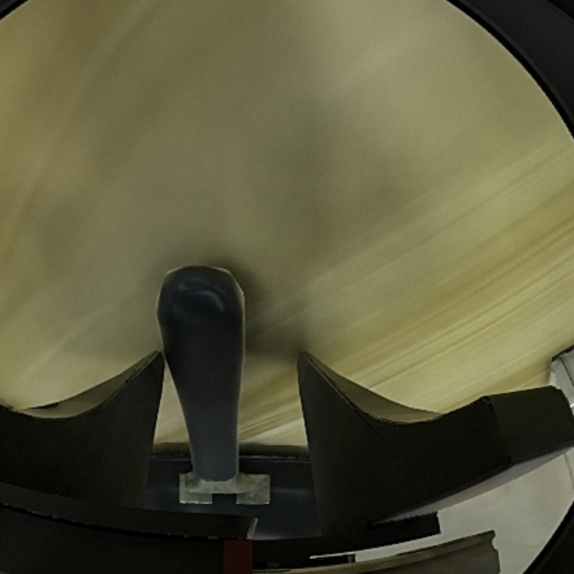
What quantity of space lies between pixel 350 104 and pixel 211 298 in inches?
2.57

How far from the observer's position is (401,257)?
11.6 centimetres

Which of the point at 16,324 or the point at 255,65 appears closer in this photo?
the point at 255,65

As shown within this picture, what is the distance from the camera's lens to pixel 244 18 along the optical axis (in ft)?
0.197

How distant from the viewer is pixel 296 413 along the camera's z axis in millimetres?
196

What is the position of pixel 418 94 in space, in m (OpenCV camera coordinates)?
(0.036, -0.051, 0.076)

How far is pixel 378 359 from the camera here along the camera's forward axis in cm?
16.1

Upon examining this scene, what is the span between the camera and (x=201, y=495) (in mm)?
197

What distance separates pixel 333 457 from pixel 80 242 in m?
0.108

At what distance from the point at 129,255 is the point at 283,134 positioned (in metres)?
0.062

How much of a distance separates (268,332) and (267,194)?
0.207 ft

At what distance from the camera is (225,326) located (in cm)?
10.1

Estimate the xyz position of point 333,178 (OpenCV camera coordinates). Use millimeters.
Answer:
(14, -31, 93)

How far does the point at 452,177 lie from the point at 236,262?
0.248 feet

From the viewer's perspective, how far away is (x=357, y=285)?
124 millimetres

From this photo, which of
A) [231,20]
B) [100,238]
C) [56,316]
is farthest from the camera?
[56,316]

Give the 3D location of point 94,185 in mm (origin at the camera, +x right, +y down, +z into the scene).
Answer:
(-54, -31, 83)

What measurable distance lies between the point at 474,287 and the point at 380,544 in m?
0.107

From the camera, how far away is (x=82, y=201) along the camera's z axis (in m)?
0.086

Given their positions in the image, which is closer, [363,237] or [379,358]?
[363,237]

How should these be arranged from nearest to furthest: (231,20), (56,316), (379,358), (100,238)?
(231,20) < (100,238) < (56,316) < (379,358)

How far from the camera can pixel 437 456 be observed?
0.046m

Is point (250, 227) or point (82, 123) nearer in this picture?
point (82, 123)
